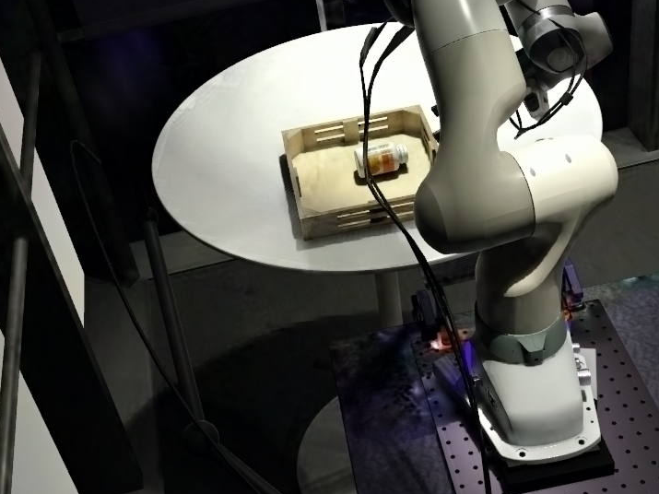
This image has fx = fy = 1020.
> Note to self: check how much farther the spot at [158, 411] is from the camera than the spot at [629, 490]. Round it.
1.6 m
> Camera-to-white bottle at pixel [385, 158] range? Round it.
1.9 m
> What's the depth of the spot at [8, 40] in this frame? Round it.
2.9 m
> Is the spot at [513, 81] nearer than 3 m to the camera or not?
yes
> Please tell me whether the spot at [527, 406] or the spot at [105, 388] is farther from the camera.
the spot at [105, 388]
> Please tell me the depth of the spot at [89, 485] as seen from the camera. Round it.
2.7 m
